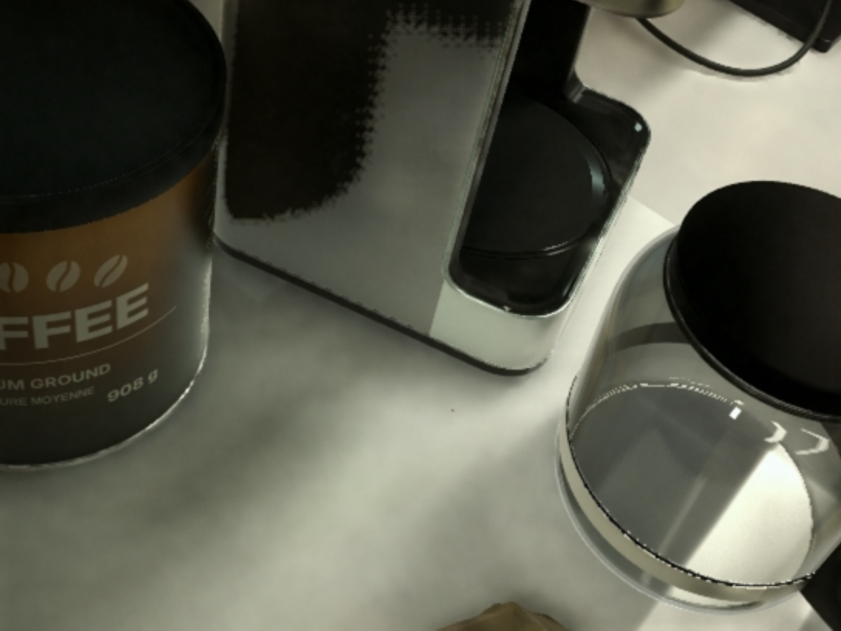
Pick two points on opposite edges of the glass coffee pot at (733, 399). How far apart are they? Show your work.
Actual size ≈ 18.8 cm
Edges: (772, 181), (772, 607)
Size in pixels = 607 - 181 = 426 px
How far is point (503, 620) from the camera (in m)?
0.473
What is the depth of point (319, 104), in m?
0.530
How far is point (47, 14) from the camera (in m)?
0.467
